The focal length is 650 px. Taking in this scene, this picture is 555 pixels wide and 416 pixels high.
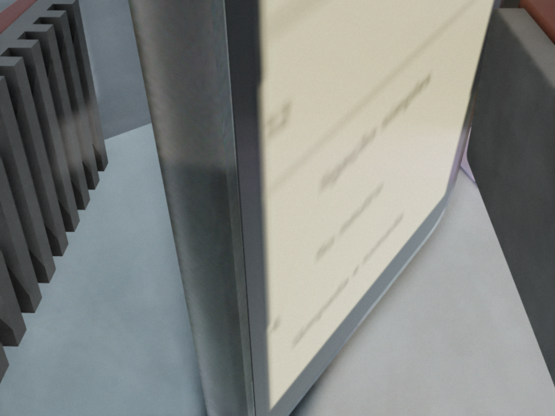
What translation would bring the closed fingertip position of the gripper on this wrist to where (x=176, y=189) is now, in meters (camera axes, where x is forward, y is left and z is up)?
(0.002, 0.012, -0.012)

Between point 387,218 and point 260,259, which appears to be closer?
point 260,259

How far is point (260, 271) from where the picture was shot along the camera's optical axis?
88mm

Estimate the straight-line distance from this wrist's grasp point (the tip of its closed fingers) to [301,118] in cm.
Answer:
0.5

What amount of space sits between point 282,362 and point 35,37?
71mm

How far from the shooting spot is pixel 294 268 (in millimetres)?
98

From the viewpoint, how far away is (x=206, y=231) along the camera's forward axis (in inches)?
3.02

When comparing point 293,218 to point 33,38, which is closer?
point 33,38

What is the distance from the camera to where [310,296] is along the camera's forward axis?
109mm

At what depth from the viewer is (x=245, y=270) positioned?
84mm

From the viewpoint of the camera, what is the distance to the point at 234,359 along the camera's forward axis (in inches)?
3.81

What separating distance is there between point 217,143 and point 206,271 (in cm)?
2.3

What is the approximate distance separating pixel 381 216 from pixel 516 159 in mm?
63

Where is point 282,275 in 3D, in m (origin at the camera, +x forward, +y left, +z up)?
(0.095, -0.001, -0.010)

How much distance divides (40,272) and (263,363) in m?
0.052

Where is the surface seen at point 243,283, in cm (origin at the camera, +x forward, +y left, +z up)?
(8.5, 0.4, -1.0)

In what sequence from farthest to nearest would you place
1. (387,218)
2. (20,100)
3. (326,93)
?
(387,218), (326,93), (20,100)

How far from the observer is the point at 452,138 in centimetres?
13.8

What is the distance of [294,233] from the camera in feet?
0.299

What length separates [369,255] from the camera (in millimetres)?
127

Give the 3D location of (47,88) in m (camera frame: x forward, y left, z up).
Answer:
(0.060, 0.021, 0.011)

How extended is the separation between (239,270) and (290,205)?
0.011 m

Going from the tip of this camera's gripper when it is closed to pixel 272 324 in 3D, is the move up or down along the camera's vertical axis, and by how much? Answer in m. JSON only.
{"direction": "down", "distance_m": 0.032}

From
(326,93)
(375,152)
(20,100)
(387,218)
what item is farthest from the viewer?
(387,218)

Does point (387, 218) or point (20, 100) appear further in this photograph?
point (387, 218)

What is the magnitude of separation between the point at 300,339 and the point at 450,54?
0.183 feet

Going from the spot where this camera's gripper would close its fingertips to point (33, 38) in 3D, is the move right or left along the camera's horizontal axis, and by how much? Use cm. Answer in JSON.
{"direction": "left", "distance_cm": 2.3}
